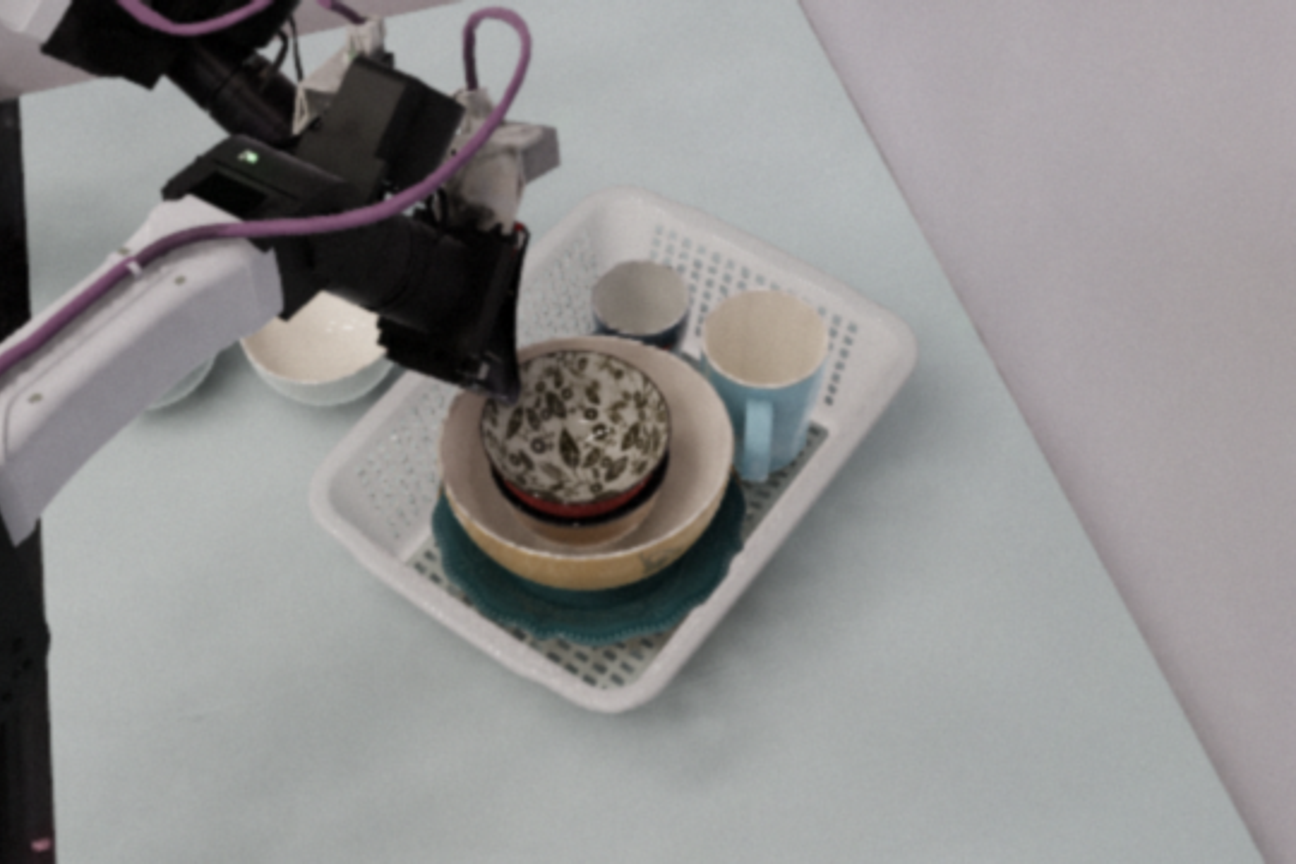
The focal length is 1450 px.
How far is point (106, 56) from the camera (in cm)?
94.4
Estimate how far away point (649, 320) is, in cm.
106.2
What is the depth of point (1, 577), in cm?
58.2
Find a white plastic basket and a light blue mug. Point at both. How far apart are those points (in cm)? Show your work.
White plastic basket: at (896, 356), depth ~ 95.0 cm
Light blue mug: at (769, 351), depth ~ 100.7 cm
Difference in the image plane ~ 7.4 cm
Depth difference = 100.7 - 95.0 = 5.7 cm
Straight-line distance = sqrt(difference in the image plane**2 + depth difference**2) = sqrt(7.4**2 + 5.7**2) = 9.3 cm
